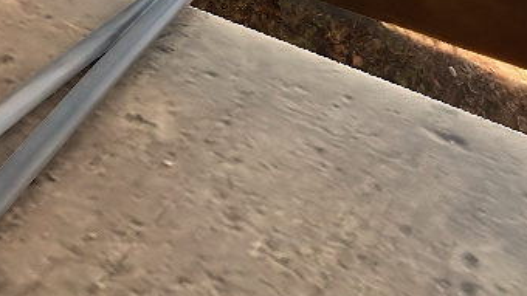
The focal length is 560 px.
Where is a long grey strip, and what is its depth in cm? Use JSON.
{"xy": [5, 196], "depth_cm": 33.2}
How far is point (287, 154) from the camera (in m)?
0.374
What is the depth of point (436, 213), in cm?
35.0
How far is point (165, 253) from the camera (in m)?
0.326
